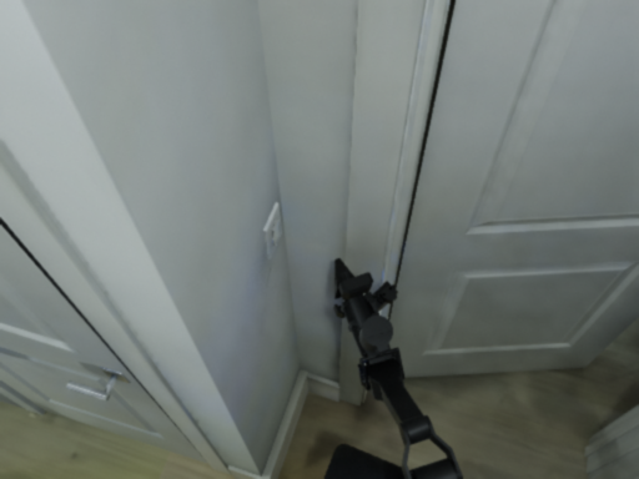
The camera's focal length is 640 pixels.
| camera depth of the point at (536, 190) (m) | 1.28 |
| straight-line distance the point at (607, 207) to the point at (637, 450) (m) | 0.83 |
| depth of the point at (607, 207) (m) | 1.36 |
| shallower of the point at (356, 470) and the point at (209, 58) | point at (209, 58) |
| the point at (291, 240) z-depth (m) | 1.40 |
